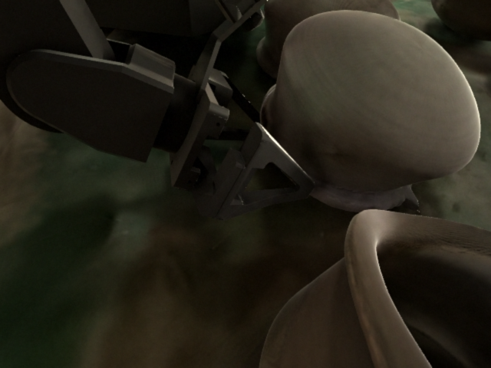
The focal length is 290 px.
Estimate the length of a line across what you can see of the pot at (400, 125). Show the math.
Physical span ≈ 15.9 cm
Edge pixels: (277, 80), (474, 153)
Span in pixels = √((474 - 277)² + (153 - 80)²) = 210 px
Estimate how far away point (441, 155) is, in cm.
20.2
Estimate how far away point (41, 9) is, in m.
0.142
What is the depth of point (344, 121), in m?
0.193
